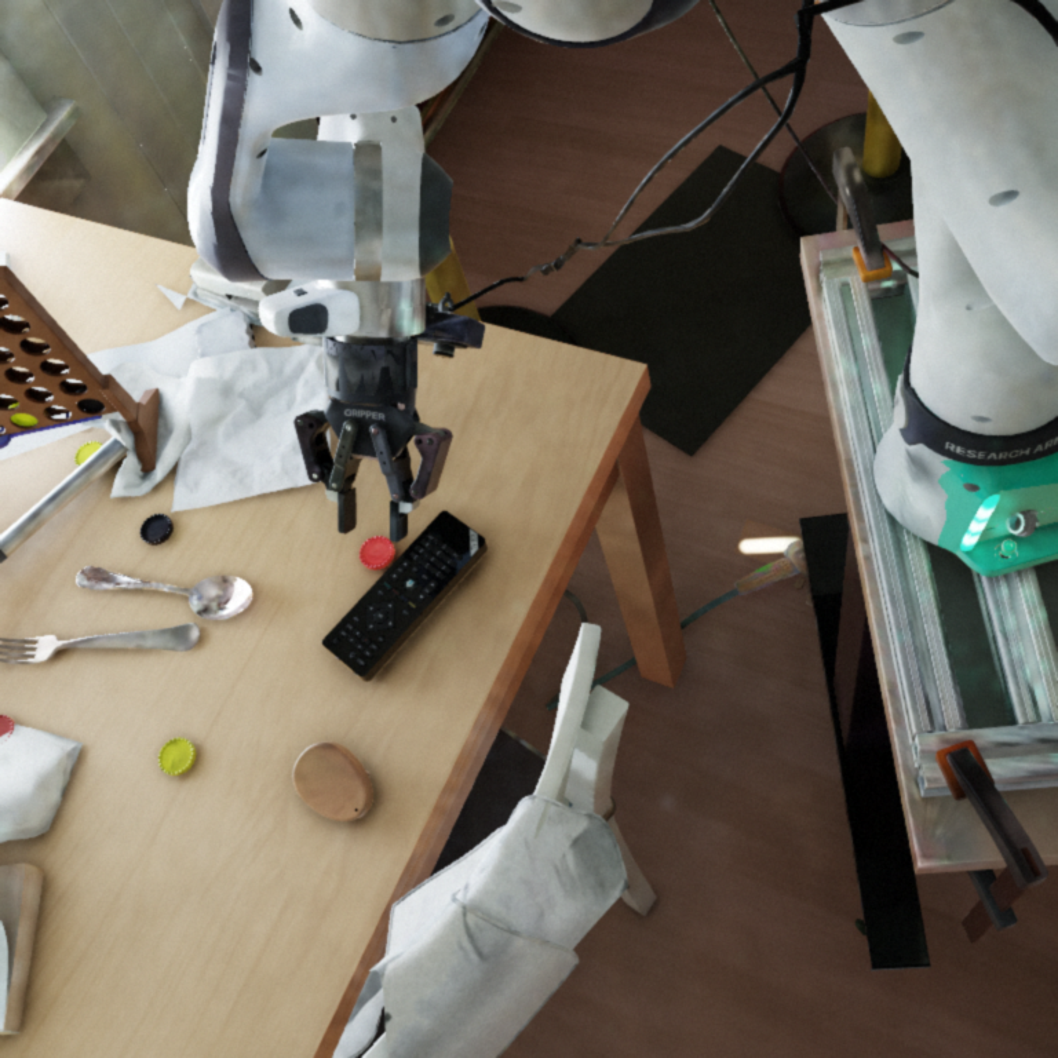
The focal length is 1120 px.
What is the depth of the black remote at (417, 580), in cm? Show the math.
Real span ≈ 16.0 cm
Endpoints: (343, 664), (467, 526)
Span in pixels = √((467 − 343)² + (664 − 526)²) = 186 px
Depth = focal length × real span ÷ span in pixels = 1120 × 16.0 ÷ 186 = 96.3 cm
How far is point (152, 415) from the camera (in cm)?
112.8
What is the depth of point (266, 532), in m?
1.050
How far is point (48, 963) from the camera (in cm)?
89.6
